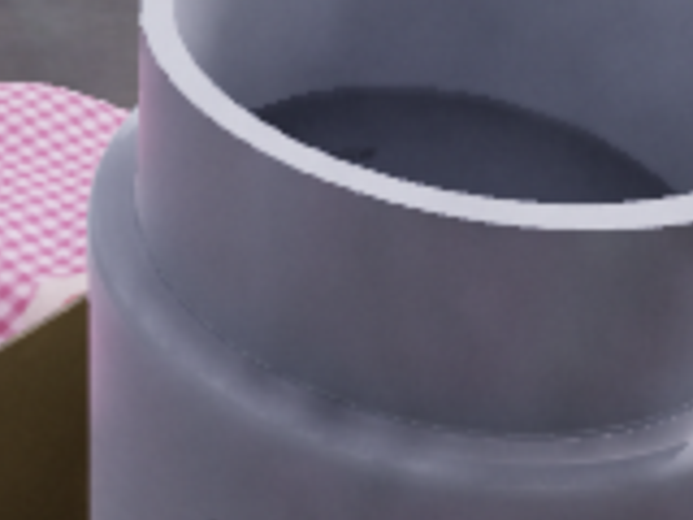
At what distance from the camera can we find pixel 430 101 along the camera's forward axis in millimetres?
114

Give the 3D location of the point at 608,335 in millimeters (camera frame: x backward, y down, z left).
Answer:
(-71, 4, -13)

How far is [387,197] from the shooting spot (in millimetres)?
66

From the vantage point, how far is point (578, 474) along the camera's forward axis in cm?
7.4

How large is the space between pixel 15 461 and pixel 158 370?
0.23m

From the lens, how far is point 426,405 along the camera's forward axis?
7.4cm

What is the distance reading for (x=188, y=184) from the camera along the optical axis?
0.07 metres

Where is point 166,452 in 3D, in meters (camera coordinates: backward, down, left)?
(-0.082, 0.013, 0.012)

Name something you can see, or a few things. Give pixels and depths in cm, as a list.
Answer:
- white supplement bottle [370, 500]: 7.4 cm

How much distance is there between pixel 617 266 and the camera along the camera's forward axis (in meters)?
0.07

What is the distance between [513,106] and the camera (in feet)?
0.37

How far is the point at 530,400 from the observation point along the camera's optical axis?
0.07 m
